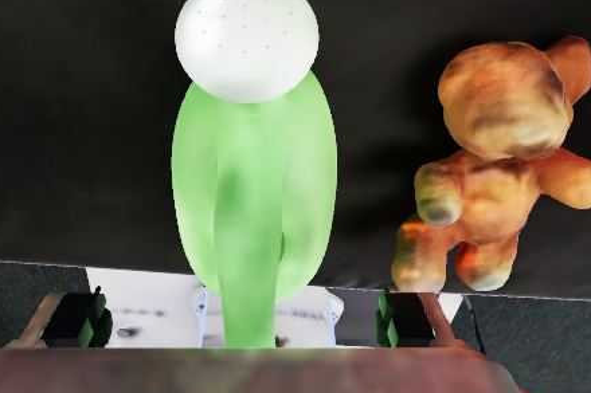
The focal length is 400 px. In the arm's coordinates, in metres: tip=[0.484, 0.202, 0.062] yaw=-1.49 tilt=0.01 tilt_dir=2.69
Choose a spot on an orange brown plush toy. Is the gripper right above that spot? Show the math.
Orange brown plush toy: pixel (525, 87)
Where the gripper would land: (246, 263)
Offset right in the picture ~ 0.112 m
Offset up in the picture ~ 0.039 m
Picture right, in the arm's axes = (cos(yaw), sin(yaw)) = (cos(-1.49), sin(-1.49)) = (0.081, -0.997)
Picture up, in the arm's axes = (-sin(yaw), cos(yaw)) = (0.997, 0.081)
Move = offset right * picture right + offset up * picture up = 0.112 * (0.081, -0.997) + 0.039 * (0.997, 0.081) = (0.048, -0.109) m
New position = tip + move = (0.484, 0.202) + (0.048, -0.109) = (0.532, 0.093) m
Length of the move = sqrt(0.048**2 + (-0.109)**2) = 0.119 m
Lined up (within 0.02 m)? 0.119 >= 0.02, so no
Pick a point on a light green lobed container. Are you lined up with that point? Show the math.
Light green lobed container: pixel (247, 172)
Where the gripper would land: (246, 263)
Offset right in the picture ~ 0.002 m
Offset up in the picture ~ 0.036 m
Picture right, in the arm's axes = (cos(yaw), sin(yaw)) = (cos(-1.49), sin(-1.49)) = (0.081, -0.997)
Picture up, in the arm's axes = (-sin(yaw), cos(yaw)) = (0.997, 0.081)
Move = offset right * picture right + offset up * picture up = 0.002 * (0.081, -0.997) + 0.036 * (0.997, 0.081) = (0.036, 0.001) m
New position = tip + move = (0.484, 0.202) + (0.036, 0.001) = (0.520, 0.203) m
Length of the move = sqrt(0.036**2 + 0.001**2) = 0.036 m
Lined up (within 0.02 m)? 0.036 >= 0.02, so no
